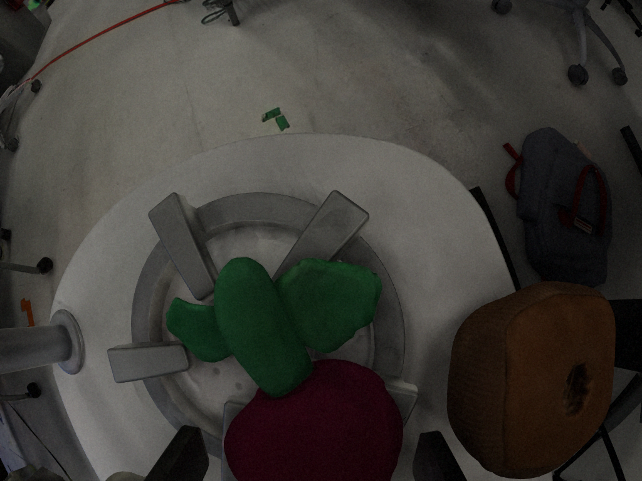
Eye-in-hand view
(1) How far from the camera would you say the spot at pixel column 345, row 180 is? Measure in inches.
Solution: The spot at pixel column 345, row 180 sits about 5.2 in away.
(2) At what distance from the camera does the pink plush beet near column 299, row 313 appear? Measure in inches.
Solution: It's roughly 3.4 in from the lens.
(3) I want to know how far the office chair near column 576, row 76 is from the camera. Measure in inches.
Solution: Around 22.1 in.
